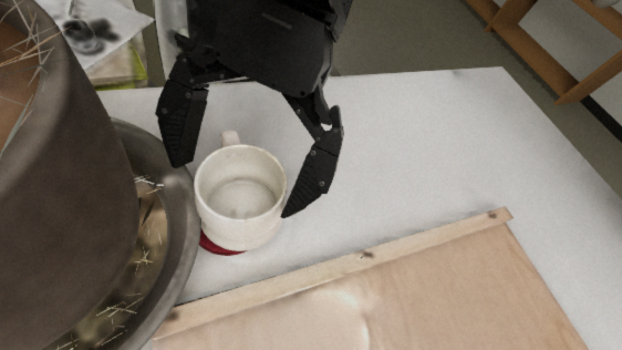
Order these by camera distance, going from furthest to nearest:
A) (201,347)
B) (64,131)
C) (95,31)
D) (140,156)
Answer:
(95,31) > (140,156) > (201,347) > (64,131)

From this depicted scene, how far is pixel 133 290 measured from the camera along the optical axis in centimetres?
26.5

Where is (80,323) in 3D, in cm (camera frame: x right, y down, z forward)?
(-19.7, 12.7, 24.5)

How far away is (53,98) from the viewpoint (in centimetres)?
12.8

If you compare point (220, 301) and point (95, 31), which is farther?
point (95, 31)

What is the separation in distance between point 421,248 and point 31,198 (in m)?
0.339

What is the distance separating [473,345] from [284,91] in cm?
33.6

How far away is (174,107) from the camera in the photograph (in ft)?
0.799

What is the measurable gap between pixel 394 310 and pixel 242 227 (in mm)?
194

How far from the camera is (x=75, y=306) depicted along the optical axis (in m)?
0.185

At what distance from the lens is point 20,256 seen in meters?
0.123

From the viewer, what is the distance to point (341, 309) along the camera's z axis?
293mm

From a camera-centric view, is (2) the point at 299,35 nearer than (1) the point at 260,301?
Yes

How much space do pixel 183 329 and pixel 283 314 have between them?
9.1cm

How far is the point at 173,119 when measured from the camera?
0.247m

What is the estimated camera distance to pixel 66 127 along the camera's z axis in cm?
13.2

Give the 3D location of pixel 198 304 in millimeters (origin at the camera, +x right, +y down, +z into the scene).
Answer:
(-102, 118, 258)
